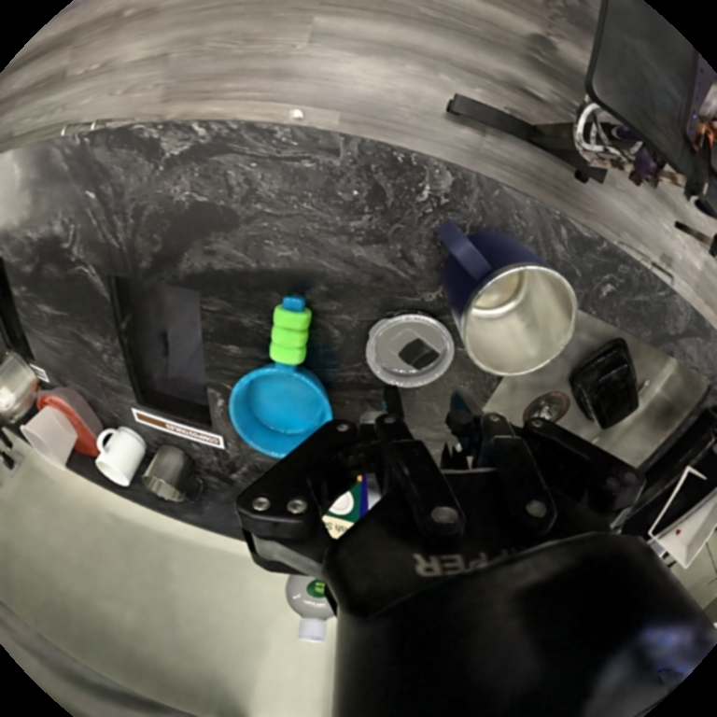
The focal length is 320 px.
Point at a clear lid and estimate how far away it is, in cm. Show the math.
Location: (415, 343)
Edge pixels: (365, 349), (453, 349)
Apparent span = 453 − 365 = 88 px
Actual span ≈ 8.9 cm
Depth = focal length × actual span ÷ apparent span = 320 × 8.9 ÷ 88 = 32.4 cm
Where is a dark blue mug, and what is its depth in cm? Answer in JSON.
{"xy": [499, 337], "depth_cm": 25.9}
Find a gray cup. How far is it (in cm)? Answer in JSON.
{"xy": [165, 478], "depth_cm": 44.0}
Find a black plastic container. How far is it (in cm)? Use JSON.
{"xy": [615, 382], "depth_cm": 46.3}
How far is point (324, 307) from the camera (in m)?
0.313
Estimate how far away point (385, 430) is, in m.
0.114
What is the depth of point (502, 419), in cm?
12.1
